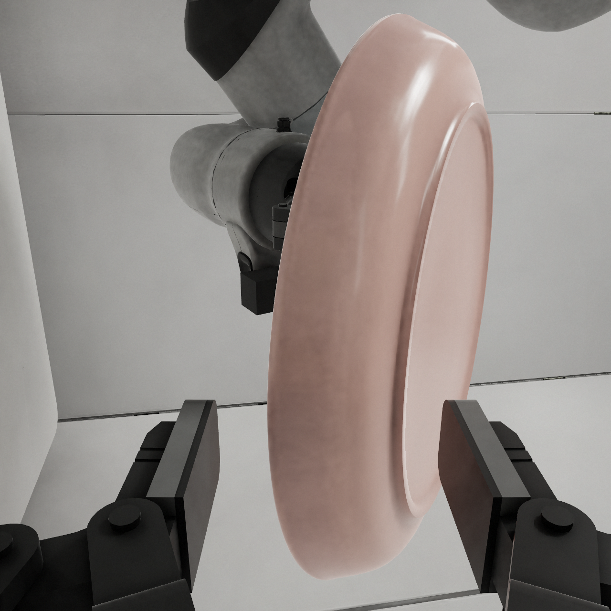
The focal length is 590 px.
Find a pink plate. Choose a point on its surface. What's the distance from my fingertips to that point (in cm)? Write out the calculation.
Where the fingertips would meet: at (330, 440), depth ~ 13.9 cm
Pink plate: at (374, 146), depth ~ 14.2 cm
Ahead = object depth - fingertip depth = 14.2 - 13.9 = 0.3 cm
Right of the fingertips ~ 1.1 cm
Down from the fingertips ~ -7.0 cm
Straight-line distance = sqrt(ahead**2 + right**2 + down**2) = sqrt(0.3**2 + 1.1**2 + (-7.0)**2) = 7.1 cm
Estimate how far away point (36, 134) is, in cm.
66.7
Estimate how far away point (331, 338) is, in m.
0.136
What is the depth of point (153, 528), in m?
0.095
